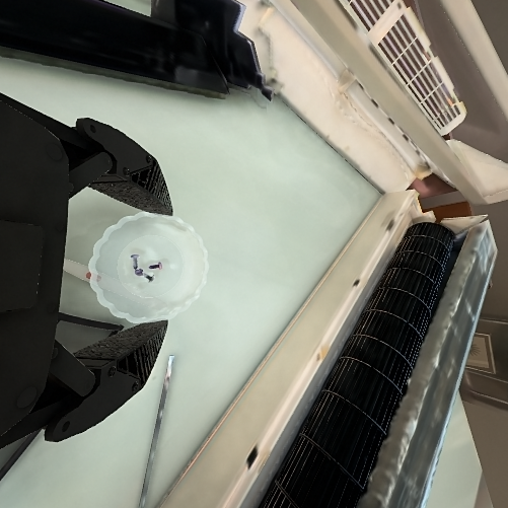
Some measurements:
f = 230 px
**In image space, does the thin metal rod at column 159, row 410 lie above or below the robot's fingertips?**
The thin metal rod at column 159, row 410 appears below the robot's fingertips in the image.

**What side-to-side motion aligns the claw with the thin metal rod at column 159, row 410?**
Roughly 4 cm to the left for the thin metal rod at column 159, row 410.

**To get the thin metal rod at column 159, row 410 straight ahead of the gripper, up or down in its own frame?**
To aim directly at the thin metal rod at column 159, row 410, the end effector must shift, in its own frame, down.

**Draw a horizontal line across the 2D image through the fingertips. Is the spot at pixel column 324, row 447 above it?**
No.

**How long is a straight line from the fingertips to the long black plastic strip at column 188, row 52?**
approx 26 cm

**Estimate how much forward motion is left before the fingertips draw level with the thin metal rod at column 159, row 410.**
6 cm from the fingertips.

